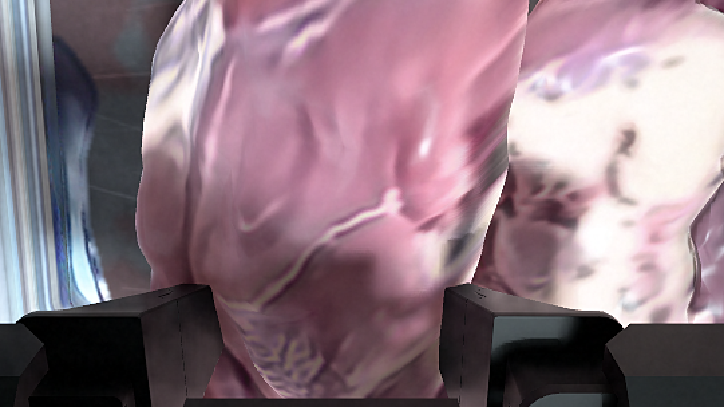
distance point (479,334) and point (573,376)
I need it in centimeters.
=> 2.3 cm.
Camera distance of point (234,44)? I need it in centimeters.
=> 17.5 cm.
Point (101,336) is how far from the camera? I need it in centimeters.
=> 14.7 cm.
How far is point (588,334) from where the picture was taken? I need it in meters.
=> 0.148 m.
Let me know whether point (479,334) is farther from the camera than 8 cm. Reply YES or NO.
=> YES.
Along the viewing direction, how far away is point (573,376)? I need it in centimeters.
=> 14.1 cm.
